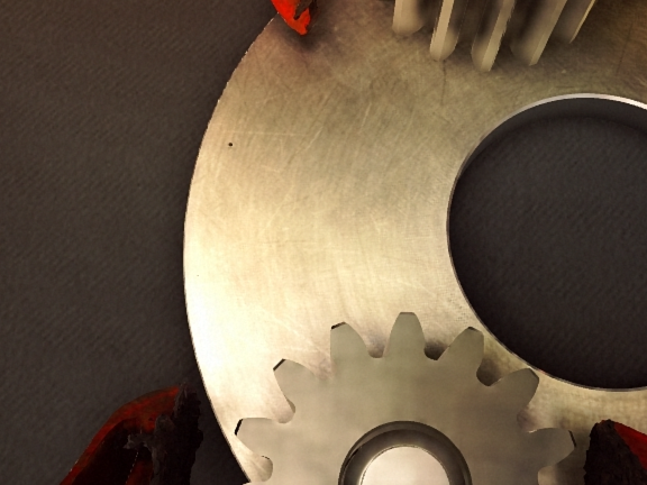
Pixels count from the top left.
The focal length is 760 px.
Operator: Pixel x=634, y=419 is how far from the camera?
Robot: ~12 cm
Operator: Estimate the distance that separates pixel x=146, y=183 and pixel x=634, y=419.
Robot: ~9 cm
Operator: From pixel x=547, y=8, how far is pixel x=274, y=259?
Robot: ~6 cm
